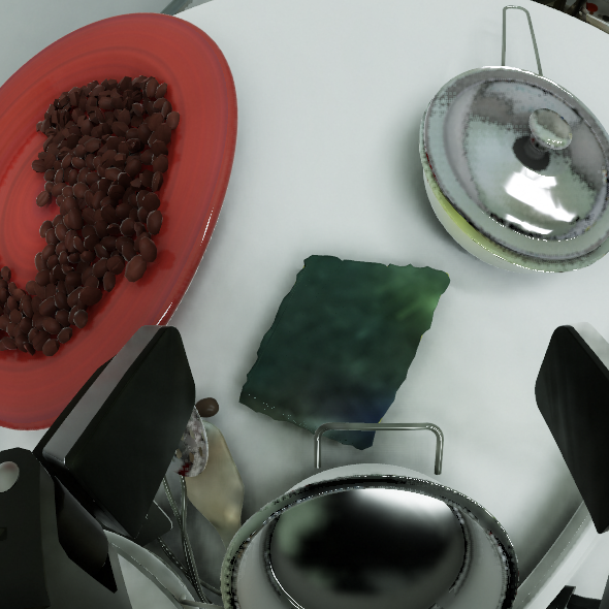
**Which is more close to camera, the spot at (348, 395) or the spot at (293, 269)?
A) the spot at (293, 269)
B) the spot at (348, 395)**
B

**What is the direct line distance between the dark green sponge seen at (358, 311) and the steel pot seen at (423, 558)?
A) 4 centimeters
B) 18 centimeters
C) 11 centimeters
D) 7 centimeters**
C

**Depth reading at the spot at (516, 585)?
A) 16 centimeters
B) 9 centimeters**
B

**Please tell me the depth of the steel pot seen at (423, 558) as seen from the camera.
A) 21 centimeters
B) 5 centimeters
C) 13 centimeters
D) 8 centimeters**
C

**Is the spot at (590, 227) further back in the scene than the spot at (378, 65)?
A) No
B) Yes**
A

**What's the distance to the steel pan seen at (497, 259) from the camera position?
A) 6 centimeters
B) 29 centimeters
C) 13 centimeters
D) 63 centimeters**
C

